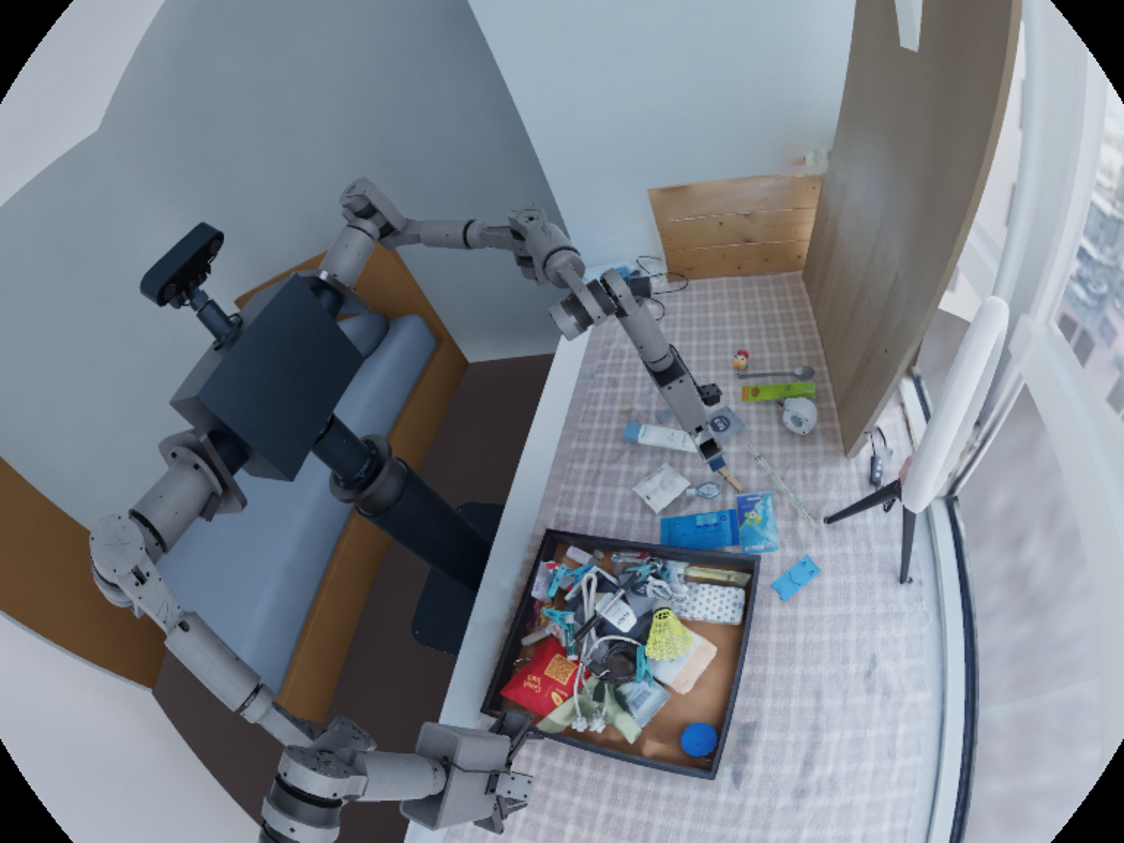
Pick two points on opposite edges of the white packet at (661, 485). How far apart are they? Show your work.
Actual size ≈ 7.5 cm
Endpoints: (645, 500), (677, 472)
Apparent size = √((677 − 645)² + (500 − 472)²) = 43 px
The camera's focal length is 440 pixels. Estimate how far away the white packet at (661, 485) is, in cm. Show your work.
Distance from the camera = focal length × actual size ÷ apparent size = 440 × 7.5 ÷ 43 = 76.7 cm
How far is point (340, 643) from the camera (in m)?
1.527
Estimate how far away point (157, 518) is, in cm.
39.7
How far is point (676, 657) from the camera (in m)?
0.536
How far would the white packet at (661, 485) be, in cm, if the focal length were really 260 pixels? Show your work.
Distance from the camera = focal length × actual size ÷ apparent size = 260 × 7.5 ÷ 43 = 45.3 cm
